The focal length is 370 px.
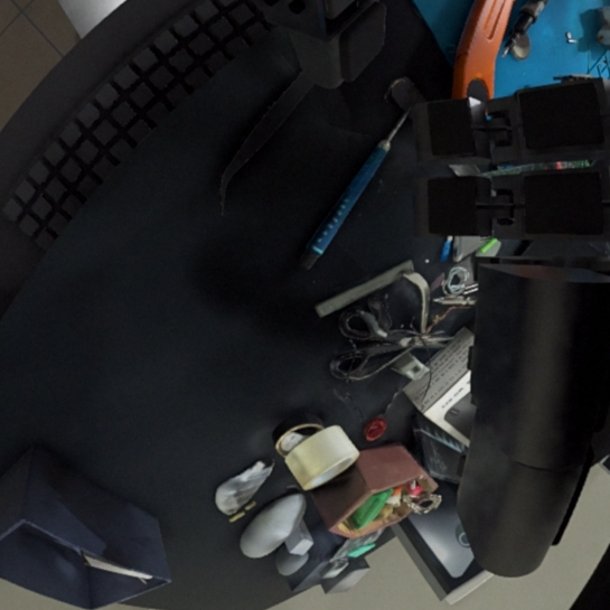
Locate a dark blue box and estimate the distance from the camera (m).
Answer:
(55,515), 0.186 m

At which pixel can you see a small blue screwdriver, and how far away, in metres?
(318, 246), 0.213 metres

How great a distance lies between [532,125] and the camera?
9.4 cm

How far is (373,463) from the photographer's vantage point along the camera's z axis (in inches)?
12.54

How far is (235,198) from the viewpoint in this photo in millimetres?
191

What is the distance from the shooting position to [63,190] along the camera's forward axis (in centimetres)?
22.1

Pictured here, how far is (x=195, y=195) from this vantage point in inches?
7.19

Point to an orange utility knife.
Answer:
(470, 53)

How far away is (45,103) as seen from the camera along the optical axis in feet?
0.65

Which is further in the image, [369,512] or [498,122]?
[369,512]

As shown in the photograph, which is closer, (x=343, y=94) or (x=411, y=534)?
(x=343, y=94)

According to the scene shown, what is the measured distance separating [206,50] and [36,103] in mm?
141

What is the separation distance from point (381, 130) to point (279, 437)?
0.24m

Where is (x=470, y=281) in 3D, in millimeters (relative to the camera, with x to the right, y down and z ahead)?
(141, -18, 289)

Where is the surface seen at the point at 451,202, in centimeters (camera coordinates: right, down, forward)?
(5.3, -3.6, 12.1)

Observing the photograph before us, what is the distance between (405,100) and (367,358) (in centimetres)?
18.9

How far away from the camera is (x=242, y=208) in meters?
0.20

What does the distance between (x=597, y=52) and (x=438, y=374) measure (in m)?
0.38

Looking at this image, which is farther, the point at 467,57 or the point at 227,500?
the point at 227,500

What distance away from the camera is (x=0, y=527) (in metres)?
0.17
